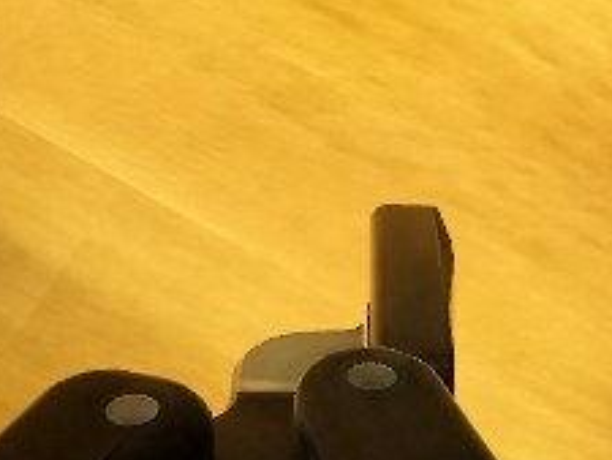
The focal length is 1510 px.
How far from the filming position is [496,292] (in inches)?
9.57

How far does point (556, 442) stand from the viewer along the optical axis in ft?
0.858

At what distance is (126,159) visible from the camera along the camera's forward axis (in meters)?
0.232

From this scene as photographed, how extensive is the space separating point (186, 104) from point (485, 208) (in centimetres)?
4.9

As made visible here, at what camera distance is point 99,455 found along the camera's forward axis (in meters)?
0.109

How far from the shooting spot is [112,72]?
22.3 centimetres

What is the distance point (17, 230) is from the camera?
0.241m

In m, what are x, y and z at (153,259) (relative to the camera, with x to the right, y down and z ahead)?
(-0.024, 0.005, 0.243)

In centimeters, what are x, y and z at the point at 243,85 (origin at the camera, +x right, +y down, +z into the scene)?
(-0.9, -2.1, 22.3)

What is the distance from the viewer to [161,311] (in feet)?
0.818

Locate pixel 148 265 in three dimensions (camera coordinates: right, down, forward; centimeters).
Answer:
(-2.5, 0.6, 24.4)

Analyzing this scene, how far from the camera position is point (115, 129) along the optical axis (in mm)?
229

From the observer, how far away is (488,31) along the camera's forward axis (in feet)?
0.708
